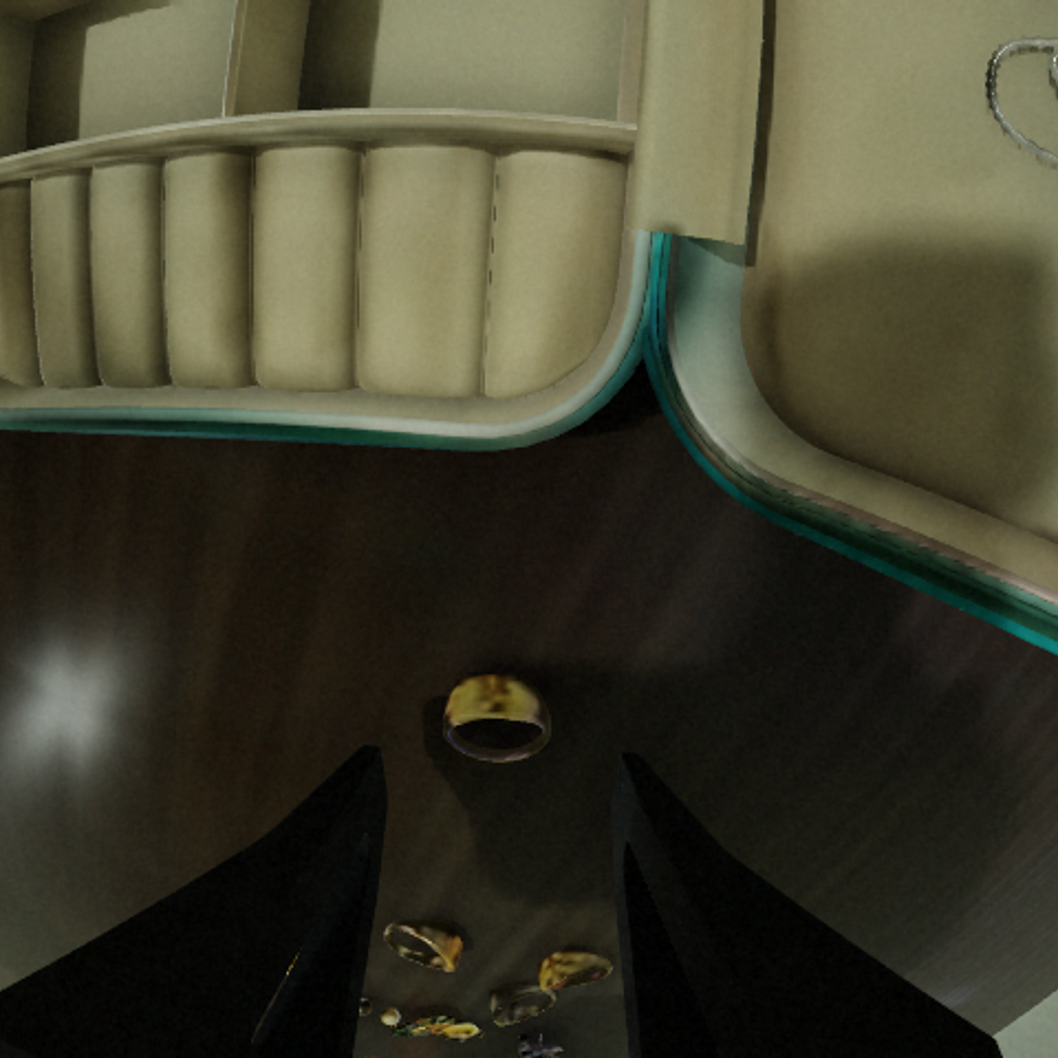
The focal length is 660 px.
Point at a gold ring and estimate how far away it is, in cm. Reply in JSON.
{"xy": [532, 708], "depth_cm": 11.0}
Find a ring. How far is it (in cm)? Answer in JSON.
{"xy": [505, 999], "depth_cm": 16.3}
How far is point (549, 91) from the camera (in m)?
0.073
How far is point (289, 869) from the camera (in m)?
0.063
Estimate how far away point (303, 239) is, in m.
0.066
